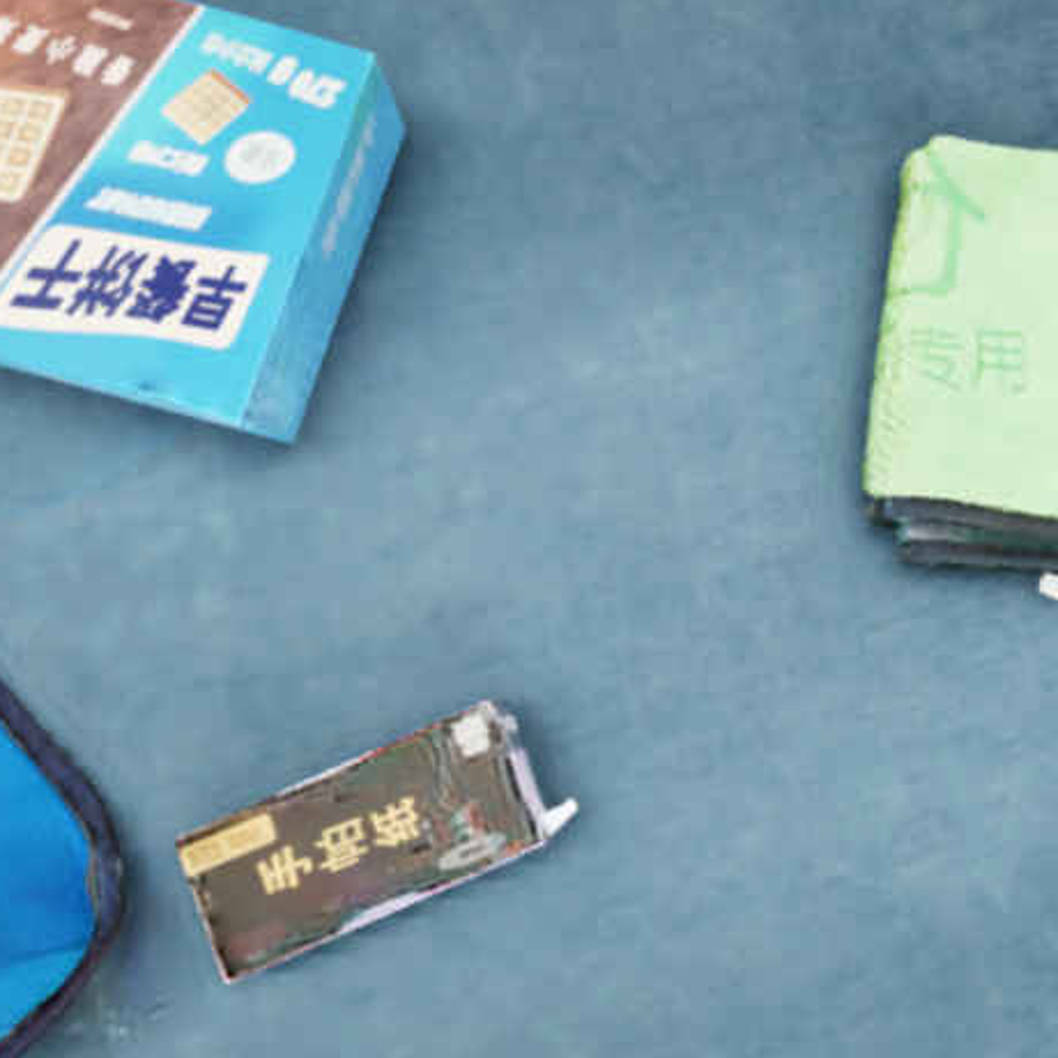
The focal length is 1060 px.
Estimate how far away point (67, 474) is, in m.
0.39
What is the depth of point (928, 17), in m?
0.42
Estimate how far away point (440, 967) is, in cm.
36.4
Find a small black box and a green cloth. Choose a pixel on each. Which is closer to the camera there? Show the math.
Small black box: at (350, 856), depth: about 33.6 cm
Green cloth: at (1056, 330), depth: about 37.5 cm
Depths: 33.6 < 37.5
Closer to the camera: small black box
